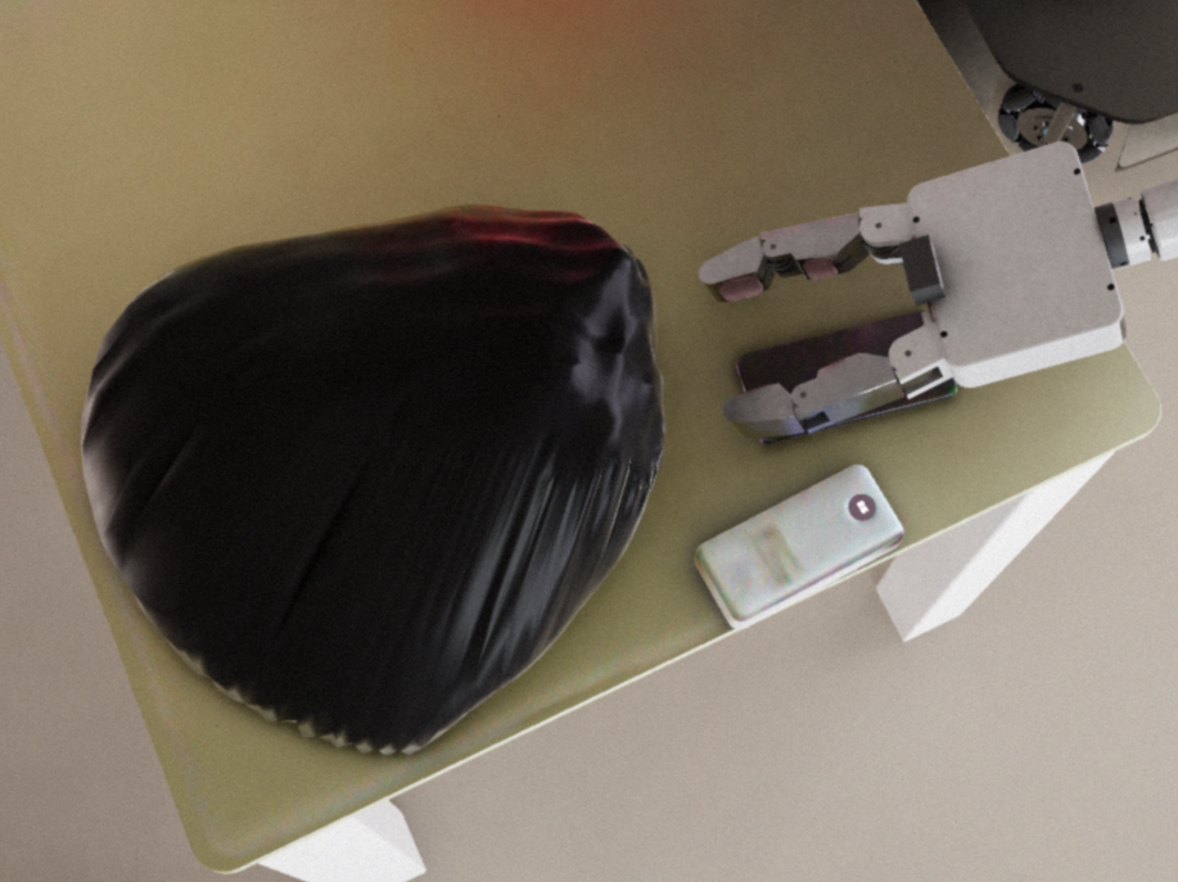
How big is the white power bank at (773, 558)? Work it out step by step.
True span ≈ 15.1 cm
Opposite edges: (710, 592), (885, 499)
Span in the image = √((885 − 710)² + (592 − 499)²) = 198 px
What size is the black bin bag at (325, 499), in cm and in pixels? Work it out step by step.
True span ≈ 40.5 cm
Opposite edges: (101, 541), (664, 436)
Span in the image = √((664 − 101)² + (541 − 436)²) = 573 px
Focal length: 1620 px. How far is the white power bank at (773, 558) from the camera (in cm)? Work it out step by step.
Depth = focal length × true span ÷ span in the image = 1620 × 15.1 ÷ 198 = 123.5 cm
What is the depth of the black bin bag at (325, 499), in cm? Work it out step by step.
Depth = focal length × true span ÷ span in the image = 1620 × 40.5 ÷ 573 = 114.5 cm
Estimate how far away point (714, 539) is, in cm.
120.6
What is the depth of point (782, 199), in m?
1.328
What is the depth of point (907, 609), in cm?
190.1
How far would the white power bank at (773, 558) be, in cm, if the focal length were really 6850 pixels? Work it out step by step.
Depth = focal length × true span ÷ span in the image = 6850 × 15.1 ÷ 198 = 522.4 cm
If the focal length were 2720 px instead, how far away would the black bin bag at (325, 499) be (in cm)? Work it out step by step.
Depth = focal length × true span ÷ span in the image = 2720 × 40.5 ÷ 573 = 192.3 cm
